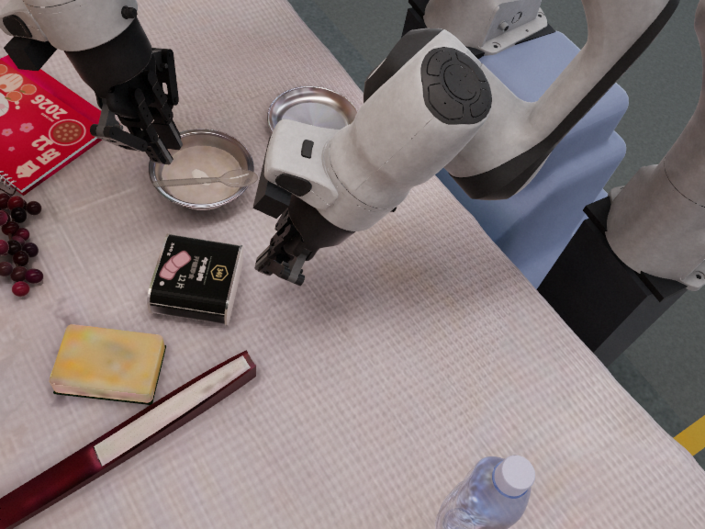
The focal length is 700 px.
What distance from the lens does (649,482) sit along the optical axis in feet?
2.645

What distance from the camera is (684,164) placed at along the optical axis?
84.4cm

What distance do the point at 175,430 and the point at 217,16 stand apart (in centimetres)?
69.9

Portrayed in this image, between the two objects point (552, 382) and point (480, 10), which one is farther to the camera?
point (480, 10)

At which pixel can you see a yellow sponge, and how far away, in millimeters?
[137, 356], 774 millimeters

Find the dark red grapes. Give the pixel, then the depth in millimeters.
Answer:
[13,230], 851 millimeters

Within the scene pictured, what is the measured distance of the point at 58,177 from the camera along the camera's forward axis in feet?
3.051

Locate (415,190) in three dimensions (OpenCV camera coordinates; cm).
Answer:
(9.0, -10.6, 99.9)

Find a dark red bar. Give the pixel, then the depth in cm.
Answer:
[194,395], 76.6 cm

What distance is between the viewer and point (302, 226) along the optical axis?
68.3 centimetres

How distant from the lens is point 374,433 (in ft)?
2.608

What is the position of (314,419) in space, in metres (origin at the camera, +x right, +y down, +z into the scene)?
(-0.043, 0.176, 0.795)

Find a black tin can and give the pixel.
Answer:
(157, 309)

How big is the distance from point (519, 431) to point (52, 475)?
513 millimetres

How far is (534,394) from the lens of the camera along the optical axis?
84.8 cm

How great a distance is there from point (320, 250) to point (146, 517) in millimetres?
386

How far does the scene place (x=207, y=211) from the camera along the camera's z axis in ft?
3.059

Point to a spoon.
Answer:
(237, 181)

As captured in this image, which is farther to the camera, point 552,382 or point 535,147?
point 552,382

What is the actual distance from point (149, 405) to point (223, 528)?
160 millimetres

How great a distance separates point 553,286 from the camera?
3.716 feet
